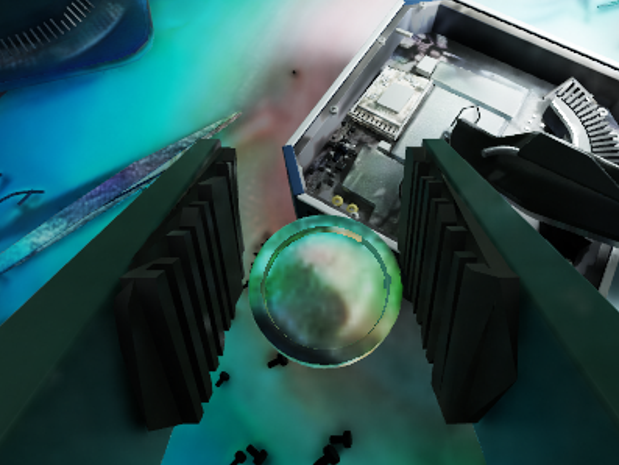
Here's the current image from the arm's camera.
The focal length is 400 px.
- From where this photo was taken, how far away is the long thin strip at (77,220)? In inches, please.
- approx. 7.4 inches
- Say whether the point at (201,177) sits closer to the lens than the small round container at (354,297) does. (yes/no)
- yes
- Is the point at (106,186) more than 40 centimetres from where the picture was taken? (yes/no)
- no
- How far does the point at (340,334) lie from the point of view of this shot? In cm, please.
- approx. 8.2 centimetres
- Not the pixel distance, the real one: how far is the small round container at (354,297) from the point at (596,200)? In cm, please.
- approx. 8.2 centimetres
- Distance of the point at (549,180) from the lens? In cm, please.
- approx. 11.7 centimetres
